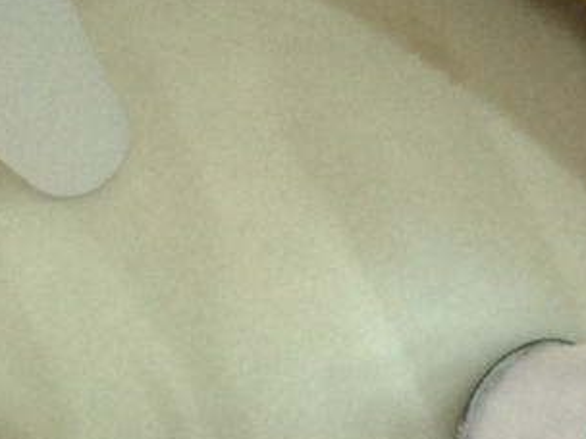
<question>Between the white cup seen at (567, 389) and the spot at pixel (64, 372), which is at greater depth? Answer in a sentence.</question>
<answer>In terms of distance to the camera, between the white cup seen at (567, 389) and the spot at pixel (64, 372) the larger belongs to the spot at pixel (64, 372).</answer>
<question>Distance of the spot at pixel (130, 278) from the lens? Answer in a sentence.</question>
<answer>From the viewpoint of this photo, the spot at pixel (130, 278) is 190 mm away.</answer>
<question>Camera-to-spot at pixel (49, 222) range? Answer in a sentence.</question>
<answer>The distance from the camera to the spot at pixel (49, 222) is 193 mm.</answer>
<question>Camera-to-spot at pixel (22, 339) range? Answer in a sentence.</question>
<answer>Along the camera's viewing axis, the spot at pixel (22, 339) is 178 mm out.</answer>
